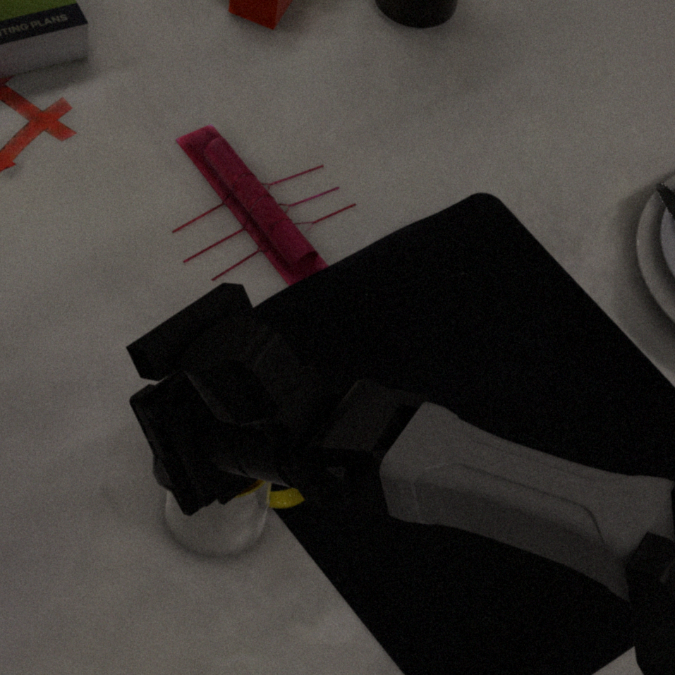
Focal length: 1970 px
What's the camera's distance to the pink holder at [246, 205], in m? Return JSON.

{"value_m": 1.77}

Tell me: the knife at [674, 204] or the surface at [183, 609], which is nearer the camera? Return JSON.

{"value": "surface at [183, 609]"}

How far does the camera sit from the surface at [415, 387], in m? Return JSON.

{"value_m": 1.70}

What depth does the camera see the surface at [161, 572] at, in m? Return JSON.

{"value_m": 1.57}

What's the camera depth reading for the surface at [376, 113], in m? Return JSON.

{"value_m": 1.88}

What's the camera's distance to the surface at [15, 545], in m? Return JSON.

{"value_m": 1.57}

